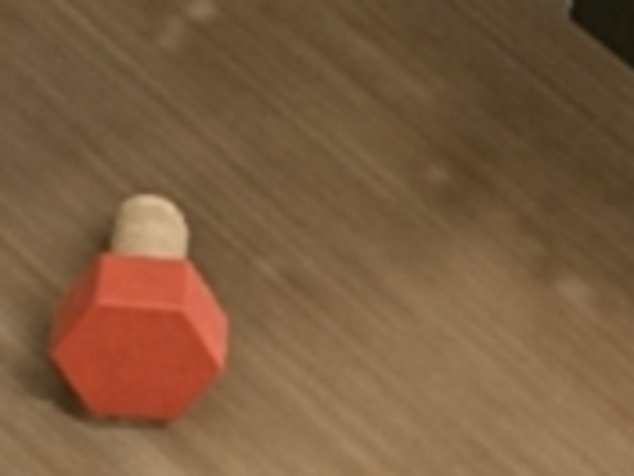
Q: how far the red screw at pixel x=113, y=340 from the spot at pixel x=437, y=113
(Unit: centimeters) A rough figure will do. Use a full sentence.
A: A straight line from the red screw at pixel x=113, y=340 to the spot at pixel x=437, y=113 would be 8 cm long.
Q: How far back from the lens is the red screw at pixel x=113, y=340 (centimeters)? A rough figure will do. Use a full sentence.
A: The camera is separated from the red screw at pixel x=113, y=340 by 54 cm.
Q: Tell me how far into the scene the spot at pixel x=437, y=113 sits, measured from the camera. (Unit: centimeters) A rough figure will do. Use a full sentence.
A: The distance between the lens and the spot at pixel x=437, y=113 is 60 cm.
